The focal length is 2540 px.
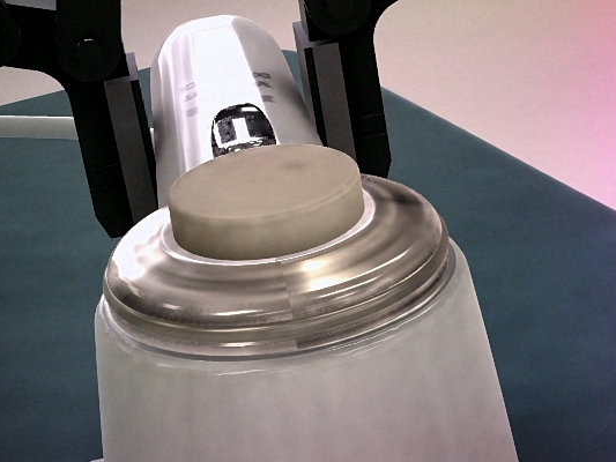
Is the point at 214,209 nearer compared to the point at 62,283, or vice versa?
the point at 214,209

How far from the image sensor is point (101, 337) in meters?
0.388

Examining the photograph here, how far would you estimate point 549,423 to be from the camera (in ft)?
1.804

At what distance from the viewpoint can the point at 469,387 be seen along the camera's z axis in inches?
15.14

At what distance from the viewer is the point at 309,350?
370 mm

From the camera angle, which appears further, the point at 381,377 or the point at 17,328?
the point at 17,328

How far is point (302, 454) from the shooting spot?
1.218ft

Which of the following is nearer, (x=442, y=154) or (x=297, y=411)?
(x=297, y=411)

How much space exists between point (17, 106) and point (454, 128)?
0.551 feet

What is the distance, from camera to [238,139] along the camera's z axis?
0.437 meters

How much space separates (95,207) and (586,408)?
129 mm

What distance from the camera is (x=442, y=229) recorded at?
0.391m

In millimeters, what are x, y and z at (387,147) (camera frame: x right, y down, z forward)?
(15, -16, 490)

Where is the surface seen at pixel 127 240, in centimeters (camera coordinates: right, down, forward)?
(-2.8, 0.2, 39.6)

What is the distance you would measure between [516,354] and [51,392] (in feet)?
0.368

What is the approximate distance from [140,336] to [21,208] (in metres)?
0.368

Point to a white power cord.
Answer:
(22,129)

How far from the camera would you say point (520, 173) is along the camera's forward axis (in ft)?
2.309
